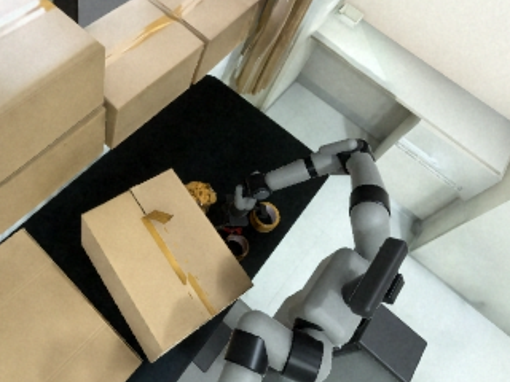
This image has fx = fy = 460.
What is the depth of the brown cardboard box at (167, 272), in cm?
122.3
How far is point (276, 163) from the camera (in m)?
1.777
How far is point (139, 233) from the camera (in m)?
1.253
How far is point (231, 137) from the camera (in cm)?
179.7
